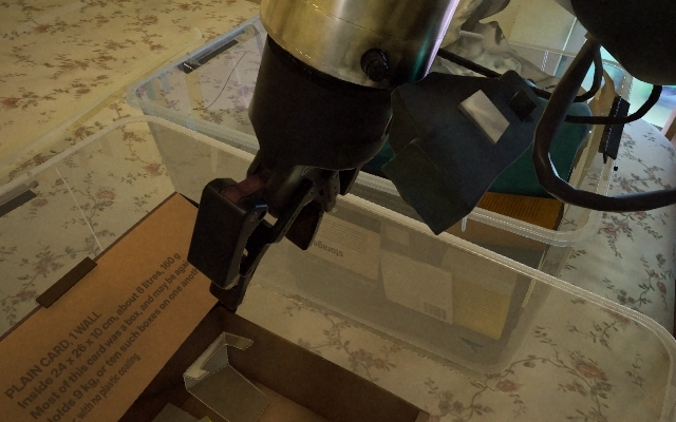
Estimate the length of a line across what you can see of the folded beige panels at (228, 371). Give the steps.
Real size ~ 9.2 cm
Edges: (203, 352), (268, 402)
Size in pixels = sqrt((268 - 203)**2 + (402 - 352)**2) = 82 px
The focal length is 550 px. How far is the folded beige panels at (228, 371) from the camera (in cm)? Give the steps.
Distance = focal length * real size / size in pixels = 550 * 9.2 / 82 = 61.7 cm
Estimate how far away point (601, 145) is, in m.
0.543
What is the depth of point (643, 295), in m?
0.781
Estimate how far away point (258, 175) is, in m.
0.287
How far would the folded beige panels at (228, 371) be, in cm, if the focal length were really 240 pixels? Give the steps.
Distance = focal length * real size / size in pixels = 240 * 9.2 / 82 = 26.9 cm
